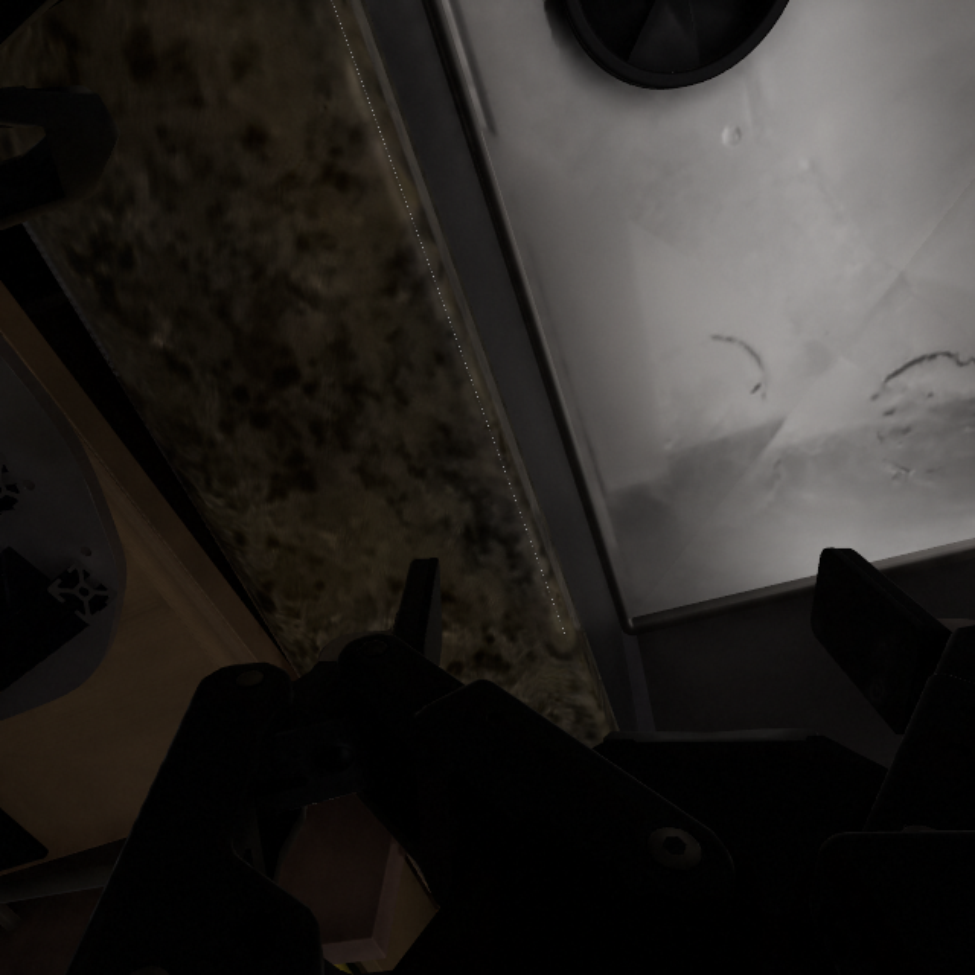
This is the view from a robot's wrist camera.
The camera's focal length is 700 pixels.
<question>What's the distance from my viewpoint to the point at x=824, y=15? No need to be exact.</question>
<answer>0.26 m</answer>
<question>What about the point at x=733, y=47, within 0.09 m of the jaw tips?</question>
<answer>nope</answer>
<question>What translation, sideways and vertical only, points the jaws at the point at x=509, y=214? No need to be exact.</question>
<answer>0.02 m to the left; 0.09 m up</answer>
<question>Does the TCP fall short of the point at x=509, y=214 after 0.3 m along its heading?</question>
<answer>nope</answer>
<question>Which way in the onboard image, up or down, gets the tool pointing at the point at x=824, y=15?</question>
<answer>up</answer>
<question>does the tool need to go right to center on the point at x=824, y=15</question>
<answer>yep</answer>
